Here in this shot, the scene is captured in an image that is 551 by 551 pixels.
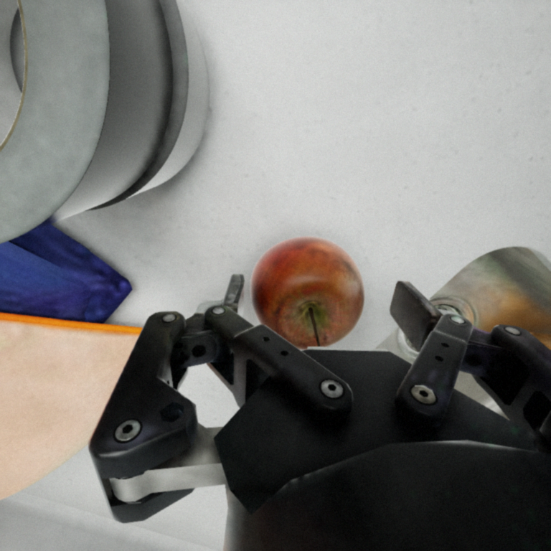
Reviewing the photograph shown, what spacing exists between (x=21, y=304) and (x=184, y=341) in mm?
138

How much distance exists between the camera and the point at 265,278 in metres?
0.15

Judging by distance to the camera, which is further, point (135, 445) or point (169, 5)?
point (169, 5)

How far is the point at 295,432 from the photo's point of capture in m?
0.07

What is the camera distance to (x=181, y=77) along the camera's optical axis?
10.6 cm

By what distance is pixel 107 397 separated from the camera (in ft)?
0.66

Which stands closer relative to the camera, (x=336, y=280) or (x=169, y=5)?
(x=169, y=5)

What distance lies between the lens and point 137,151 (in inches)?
3.76

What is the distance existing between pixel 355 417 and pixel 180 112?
0.12 meters

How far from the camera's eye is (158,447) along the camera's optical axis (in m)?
0.07

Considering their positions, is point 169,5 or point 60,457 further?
point 60,457

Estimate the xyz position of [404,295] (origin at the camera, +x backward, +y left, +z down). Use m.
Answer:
(-0.153, -0.068, 0.011)

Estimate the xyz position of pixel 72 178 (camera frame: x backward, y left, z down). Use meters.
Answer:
(-0.072, 0.051, -0.024)

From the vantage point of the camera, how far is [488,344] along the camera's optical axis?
0.12 metres

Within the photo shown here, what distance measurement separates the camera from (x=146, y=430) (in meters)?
0.07

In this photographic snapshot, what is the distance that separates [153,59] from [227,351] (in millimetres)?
104

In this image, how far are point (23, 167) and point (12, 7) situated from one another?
126mm
